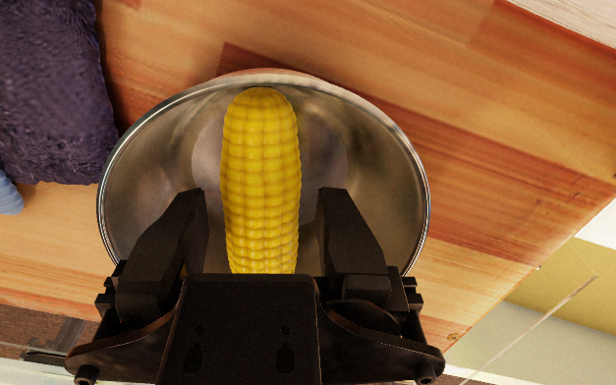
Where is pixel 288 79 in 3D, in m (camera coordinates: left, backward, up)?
(0.005, -0.097, 0.030)

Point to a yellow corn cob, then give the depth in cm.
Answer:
[257, 183], 13.0 cm

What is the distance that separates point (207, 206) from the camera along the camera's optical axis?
0.583ft

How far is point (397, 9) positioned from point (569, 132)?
0.096 metres

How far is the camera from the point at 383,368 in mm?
100

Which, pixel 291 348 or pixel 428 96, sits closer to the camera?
pixel 291 348

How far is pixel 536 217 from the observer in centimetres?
19.4

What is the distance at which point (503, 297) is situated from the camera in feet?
0.760

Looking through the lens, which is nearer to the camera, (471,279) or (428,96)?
(428,96)

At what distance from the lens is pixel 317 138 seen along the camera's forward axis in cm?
15.9

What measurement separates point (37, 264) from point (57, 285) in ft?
0.059

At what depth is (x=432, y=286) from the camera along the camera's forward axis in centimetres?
22.3

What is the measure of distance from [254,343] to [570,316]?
45.8 cm

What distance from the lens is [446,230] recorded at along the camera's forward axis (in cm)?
19.7

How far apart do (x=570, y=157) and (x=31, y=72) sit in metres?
0.225

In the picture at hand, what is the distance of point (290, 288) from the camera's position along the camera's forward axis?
0.077 m

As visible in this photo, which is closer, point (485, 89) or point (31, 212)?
point (485, 89)

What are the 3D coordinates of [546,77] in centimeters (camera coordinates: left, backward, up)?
(-9.4, -15.1, 4.6)
